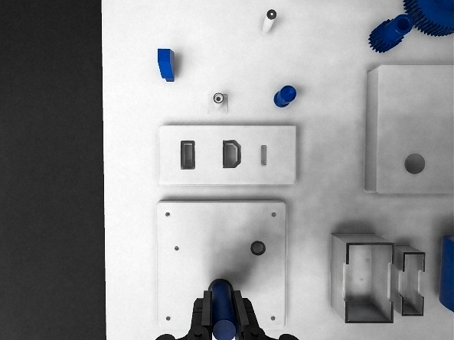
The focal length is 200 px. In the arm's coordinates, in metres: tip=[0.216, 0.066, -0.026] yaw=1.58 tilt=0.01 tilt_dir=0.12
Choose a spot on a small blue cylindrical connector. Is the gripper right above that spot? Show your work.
Small blue cylindrical connector: pixel (284, 99)
Where the gripper would land: (220, 285)
Offset right in the image ≈ 0.050 m
Offset up in the image ≈ 0.162 m
Image right, in the arm's axes = (cos(yaw), sin(yaw)) = (cos(1.58), sin(1.58)) = (-0.009, 1.000)
Image up, in the arm's axes = (-sin(yaw), cos(yaw)) = (-1.000, -0.009)
Move = offset right * image right + offset up * image up = 0.050 * (-0.009, 1.000) + 0.162 * (-1.000, -0.009) = (-0.162, 0.049) m
New position = tip + move = (0.216, 0.066) + (-0.162, 0.049) = (0.054, 0.115) m
Length of the move = sqrt((-0.162)^2 + 0.049^2) = 0.169 m
Lined up (within 0.02 m)? 0.169 >= 0.02, so no
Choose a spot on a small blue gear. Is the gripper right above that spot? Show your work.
Small blue gear: pixel (390, 38)
Where the gripper would land: (220, 285)
Offset right in the image ≈ 0.137 m
Offset up in the image ≈ 0.211 m
Image right, in the arm's axes = (cos(yaw), sin(yaw)) = (cos(1.58), sin(1.58)) = (-0.009, 1.000)
Image up, in the arm's axes = (-sin(yaw), cos(yaw)) = (-1.000, -0.009)
Move = offset right * image right + offset up * image up = 0.137 * (-0.009, 1.000) + 0.211 * (-1.000, -0.009) = (-0.212, 0.135) m
New position = tip + move = (0.216, 0.066) + (-0.212, 0.135) = (0.004, 0.201) m
Length of the move = sqrt((-0.212)^2 + 0.135^2) = 0.251 m
Lined up (within 0.02 m)? 0.251 >= 0.02, so no
